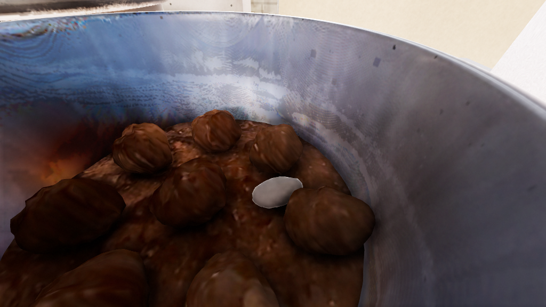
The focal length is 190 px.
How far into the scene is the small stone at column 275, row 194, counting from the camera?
84 mm
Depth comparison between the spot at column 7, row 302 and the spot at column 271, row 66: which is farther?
The spot at column 271, row 66
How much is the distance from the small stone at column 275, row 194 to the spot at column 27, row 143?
111 mm
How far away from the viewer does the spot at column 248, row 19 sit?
104 mm
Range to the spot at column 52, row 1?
136 mm
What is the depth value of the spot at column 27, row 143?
83 mm
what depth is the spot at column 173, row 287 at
66 mm
